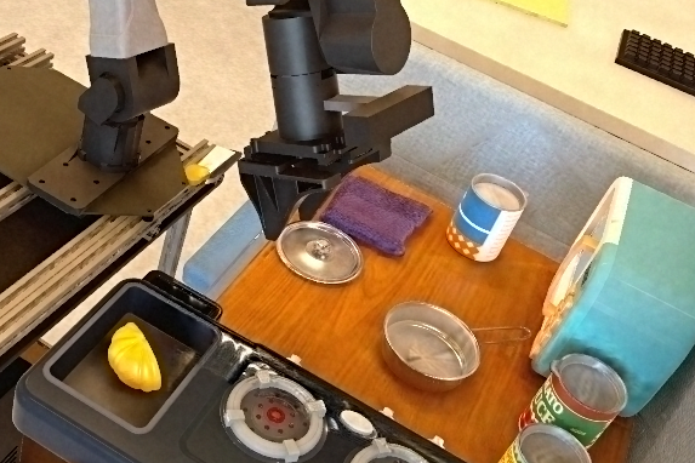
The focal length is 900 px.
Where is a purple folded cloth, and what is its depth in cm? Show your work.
Pixel: (351, 203)
Edges: (335, 193), (413, 232)
Span in pixels = sqrt((413 - 335)**2 + (232 - 193)**2) = 87 px
Physical span ~ 10.1 cm
Distance from the camera = focal length * physical span / span in pixels = 900 * 10.1 / 87 = 104.5 cm
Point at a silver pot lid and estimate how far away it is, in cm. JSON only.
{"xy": [306, 240], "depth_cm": 98.3}
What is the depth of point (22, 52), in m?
1.18
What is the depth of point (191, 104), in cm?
238.2
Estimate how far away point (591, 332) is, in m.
0.84
